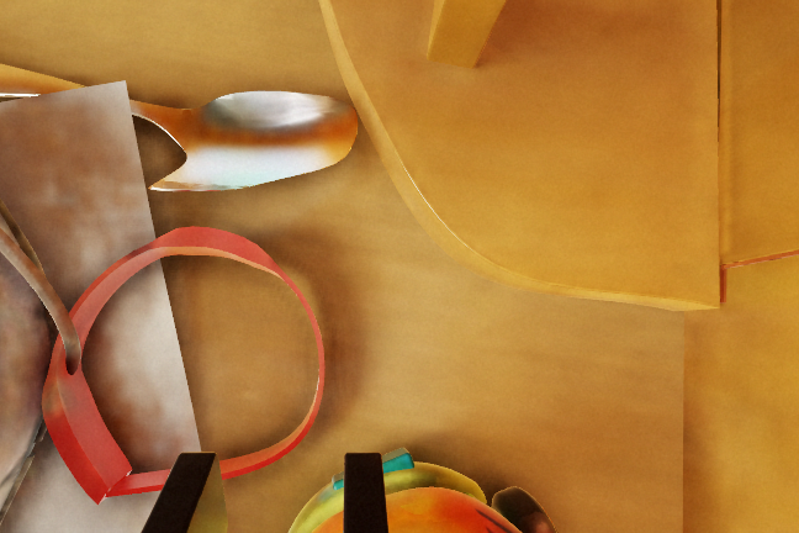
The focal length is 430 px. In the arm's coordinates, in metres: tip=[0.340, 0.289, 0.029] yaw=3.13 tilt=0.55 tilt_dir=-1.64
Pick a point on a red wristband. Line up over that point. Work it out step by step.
Red wristband: pixel (158, 248)
Going straight down, the gripper lands at: (304, 433)
Gap right in the image ≈ -0.048 m
Gap up in the image ≈ 0.058 m
Image right, in the arm's axes = (cos(yaw), sin(yaw)) = (cos(3.13), sin(3.13)) = (-1.000, 0.012)
Image up, in the arm's axes = (-sin(yaw), cos(yaw)) = (-0.012, -1.000)
Move = gap right × image right + gap up × image up = -0.048 × (-1.000, 0.012) + 0.058 × (-0.012, -1.000) = (0.047, -0.059) m
Target = tip + move = (0.340, 0.289) + (0.047, -0.059) = (0.387, 0.230) m
Length of the move = √(0.047² + (-0.059)²) = 0.075 m
Lined up already (within 0.02 m)? 0.075 ≥ 0.02, so no
